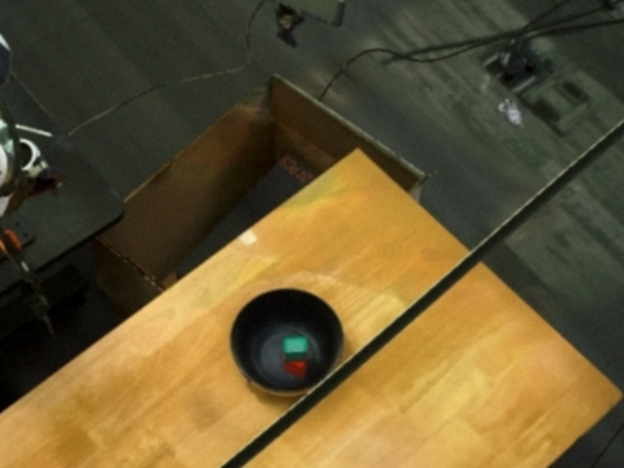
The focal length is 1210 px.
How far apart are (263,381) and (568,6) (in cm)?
174.1

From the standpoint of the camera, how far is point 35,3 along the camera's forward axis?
314.8 centimetres

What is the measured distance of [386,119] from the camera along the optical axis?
2.99 meters

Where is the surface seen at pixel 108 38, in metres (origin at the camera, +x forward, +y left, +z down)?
(3.099, 0.520, -0.500)

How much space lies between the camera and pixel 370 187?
2.03 meters

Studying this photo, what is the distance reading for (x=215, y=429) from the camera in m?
1.82

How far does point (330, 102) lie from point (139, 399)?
1347 mm

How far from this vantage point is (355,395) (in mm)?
1849

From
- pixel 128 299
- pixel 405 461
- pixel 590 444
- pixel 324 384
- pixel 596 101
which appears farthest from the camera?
pixel 596 101

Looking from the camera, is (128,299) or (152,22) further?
(152,22)

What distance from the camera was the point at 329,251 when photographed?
1970 millimetres

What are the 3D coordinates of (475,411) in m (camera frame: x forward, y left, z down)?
(1.841, -0.248, 0.269)

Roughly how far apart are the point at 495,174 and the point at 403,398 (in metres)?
1.18

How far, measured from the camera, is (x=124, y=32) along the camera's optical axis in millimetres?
3109

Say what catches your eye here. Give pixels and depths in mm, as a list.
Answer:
- black bowl (268,330): 1893 mm

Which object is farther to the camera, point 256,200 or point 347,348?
point 256,200

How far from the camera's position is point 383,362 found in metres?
1.88

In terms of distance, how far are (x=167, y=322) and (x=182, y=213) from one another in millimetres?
746
